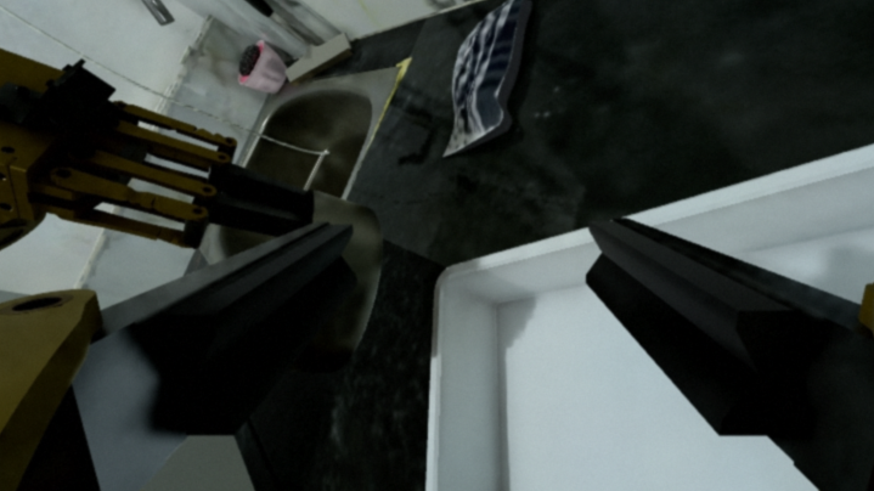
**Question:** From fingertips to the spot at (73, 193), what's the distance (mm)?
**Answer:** 216 mm

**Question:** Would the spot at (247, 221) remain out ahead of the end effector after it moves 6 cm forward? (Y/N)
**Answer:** Y

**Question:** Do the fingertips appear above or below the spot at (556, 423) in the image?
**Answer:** Above

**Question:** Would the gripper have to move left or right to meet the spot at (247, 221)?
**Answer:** Left

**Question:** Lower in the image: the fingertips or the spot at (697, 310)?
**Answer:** The spot at (697, 310)

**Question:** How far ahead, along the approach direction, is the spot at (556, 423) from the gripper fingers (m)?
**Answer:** 0.085 m

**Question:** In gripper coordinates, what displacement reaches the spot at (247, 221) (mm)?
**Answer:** Left: 148 mm, then down: 15 mm, then forward: 122 mm

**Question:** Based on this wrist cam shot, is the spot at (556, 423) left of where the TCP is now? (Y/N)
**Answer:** N

